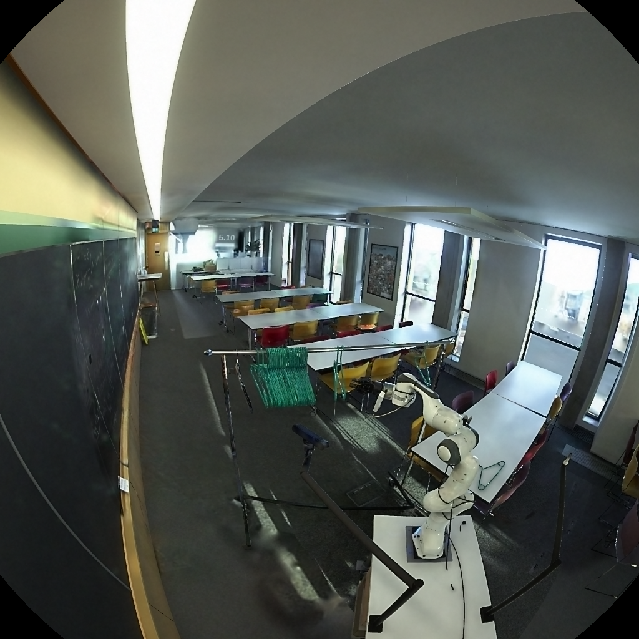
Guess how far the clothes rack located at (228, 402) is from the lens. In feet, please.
4.7 ft
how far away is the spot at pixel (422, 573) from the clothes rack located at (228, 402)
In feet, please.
4.6 ft
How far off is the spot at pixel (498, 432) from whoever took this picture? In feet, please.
6.6 ft
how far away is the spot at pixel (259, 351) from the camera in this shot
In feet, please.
4.6 ft
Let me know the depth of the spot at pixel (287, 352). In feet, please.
4.7 ft
